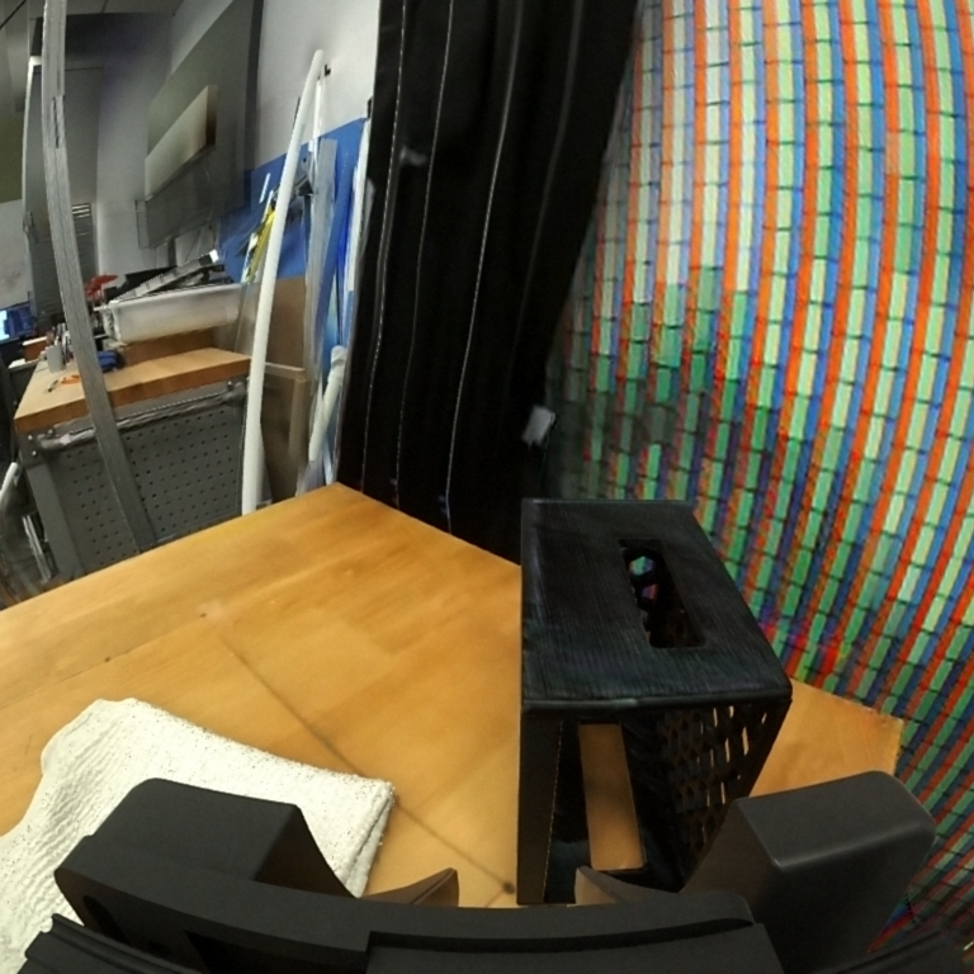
How far must you still advance to be level with pixel (274, 759)? [millimeters] Just the number.
108
Lateral shift needed to align the end effector with pixel (736, 714)? [millimeters]
75 to the right
How far should I advance the hand so its fingertips are level with pixel (736, 714)? [millimeters] Just the number.
44
Measure the gap from the fingertips to pixel (307, 558). [millimeters] Just the number.
382
how far left or right do the fingers have to go to be in line with pixel (274, 759)
[millimeters]
124 to the left
